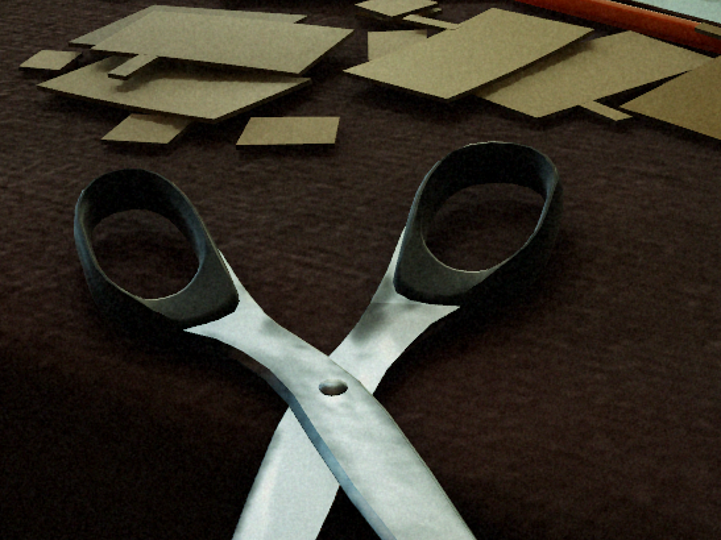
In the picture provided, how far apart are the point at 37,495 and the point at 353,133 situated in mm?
138

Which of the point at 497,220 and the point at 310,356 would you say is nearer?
the point at 310,356

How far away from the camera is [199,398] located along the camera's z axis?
27.9cm

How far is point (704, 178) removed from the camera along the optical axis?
353 millimetres

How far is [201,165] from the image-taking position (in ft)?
1.236

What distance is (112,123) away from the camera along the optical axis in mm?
406

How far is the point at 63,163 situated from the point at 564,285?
0.139 metres

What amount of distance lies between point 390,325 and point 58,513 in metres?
0.073

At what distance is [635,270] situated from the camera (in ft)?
1.030

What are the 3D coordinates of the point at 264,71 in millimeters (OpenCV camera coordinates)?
(-26, -54, 419)

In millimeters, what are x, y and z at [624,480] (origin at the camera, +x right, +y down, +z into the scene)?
(42, 34, 249)

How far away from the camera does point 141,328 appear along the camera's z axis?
29.6 centimetres

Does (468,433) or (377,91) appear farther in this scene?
(377,91)

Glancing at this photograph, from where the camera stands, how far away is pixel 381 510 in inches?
9.37

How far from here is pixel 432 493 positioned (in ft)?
0.791

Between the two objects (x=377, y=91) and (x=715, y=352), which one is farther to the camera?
(x=377, y=91)

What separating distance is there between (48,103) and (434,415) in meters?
0.197

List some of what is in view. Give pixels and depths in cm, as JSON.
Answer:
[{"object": "steel ruler", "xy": [704, 0], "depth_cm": 44.9}, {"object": "cardboard rectangle", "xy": [687, 102], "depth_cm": 38.6}, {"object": "steel scissors", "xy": [368, 459], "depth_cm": 25.0}]
